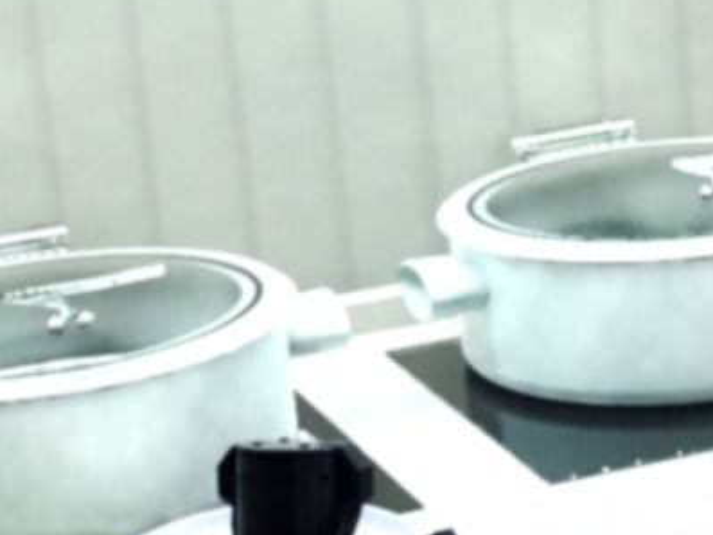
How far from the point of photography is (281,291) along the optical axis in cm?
179.3

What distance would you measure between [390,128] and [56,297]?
49.9cm

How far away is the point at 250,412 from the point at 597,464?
0.230m

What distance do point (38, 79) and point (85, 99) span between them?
3.9 centimetres

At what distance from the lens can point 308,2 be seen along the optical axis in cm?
207.6

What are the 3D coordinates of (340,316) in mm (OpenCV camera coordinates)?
(-11, 34, 1833)

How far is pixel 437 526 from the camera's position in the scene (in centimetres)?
167.8

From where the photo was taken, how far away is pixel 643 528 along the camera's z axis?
1.638 metres

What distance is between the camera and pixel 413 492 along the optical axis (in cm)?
174.3

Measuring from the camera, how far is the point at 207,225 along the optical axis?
209.1 cm

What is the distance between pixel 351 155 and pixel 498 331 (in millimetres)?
277

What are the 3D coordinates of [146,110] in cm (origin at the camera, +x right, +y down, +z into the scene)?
(-16.2, -12.1, 205.6)

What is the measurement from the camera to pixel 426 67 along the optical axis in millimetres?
2117

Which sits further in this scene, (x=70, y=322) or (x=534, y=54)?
(x=534, y=54)

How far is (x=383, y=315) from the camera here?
2.105m

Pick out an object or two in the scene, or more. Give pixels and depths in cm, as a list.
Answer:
- wide white pot (557, 302): 184.6 cm

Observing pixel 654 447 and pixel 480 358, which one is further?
pixel 480 358

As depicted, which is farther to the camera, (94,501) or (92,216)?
(92,216)
